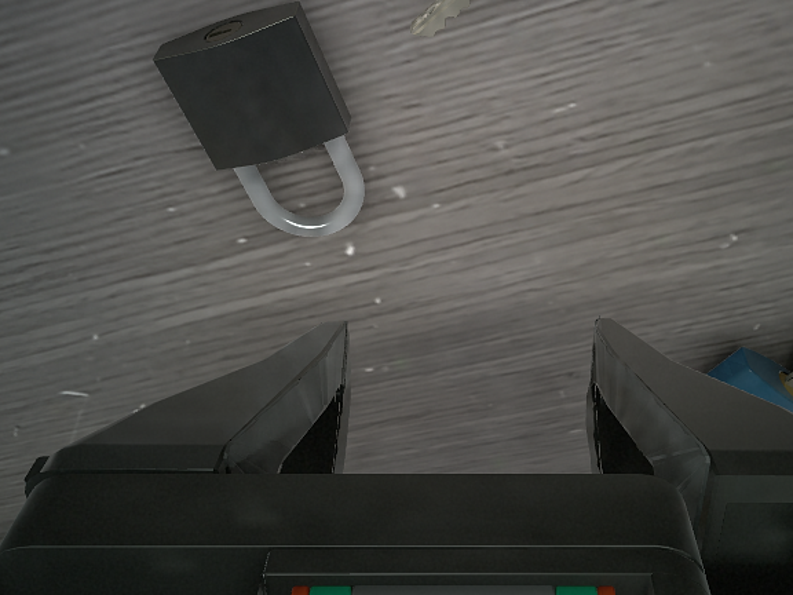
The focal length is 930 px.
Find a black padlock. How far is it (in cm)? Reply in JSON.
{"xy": [242, 62], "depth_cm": 18.5}
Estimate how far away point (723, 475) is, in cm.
9.8
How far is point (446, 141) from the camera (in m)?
0.212
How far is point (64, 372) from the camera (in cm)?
25.8
